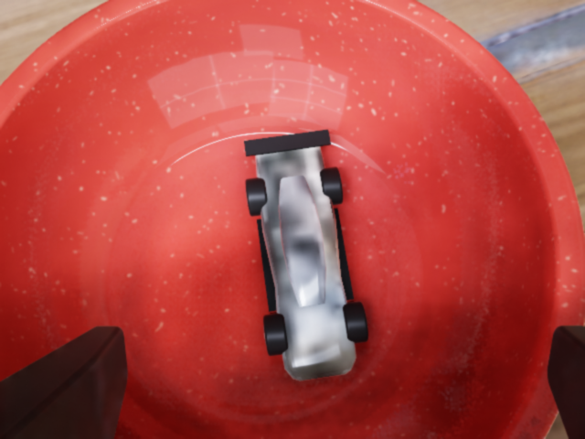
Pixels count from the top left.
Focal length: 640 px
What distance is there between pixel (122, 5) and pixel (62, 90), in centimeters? 3.0 centimeters
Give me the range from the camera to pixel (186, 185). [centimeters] 21.7 centimeters
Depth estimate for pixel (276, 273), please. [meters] 0.199 meters
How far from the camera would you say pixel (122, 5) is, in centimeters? 18.1 centimeters
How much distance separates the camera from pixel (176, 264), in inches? 8.3 inches
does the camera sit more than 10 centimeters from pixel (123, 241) yes
